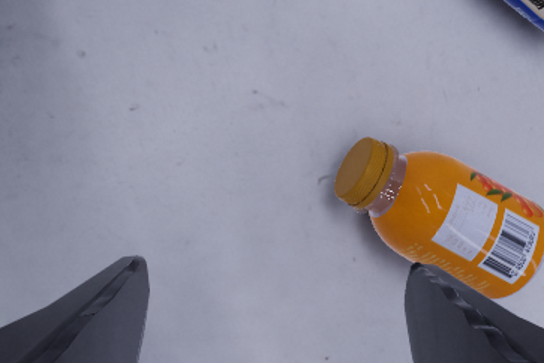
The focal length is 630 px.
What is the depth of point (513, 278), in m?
0.350
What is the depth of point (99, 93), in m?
0.338
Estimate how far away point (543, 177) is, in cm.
42.1
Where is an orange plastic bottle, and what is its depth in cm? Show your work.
Pixel: (450, 222)
Edge pixels: (377, 181), (542, 264)
Apparent span = sqrt((542 - 377)^2 + (264 - 181)^2) = 185 px
Real span ≈ 10.5 cm
Depth = focal length * real span / apparent span = 630 * 10.5 / 185 = 35.8 cm
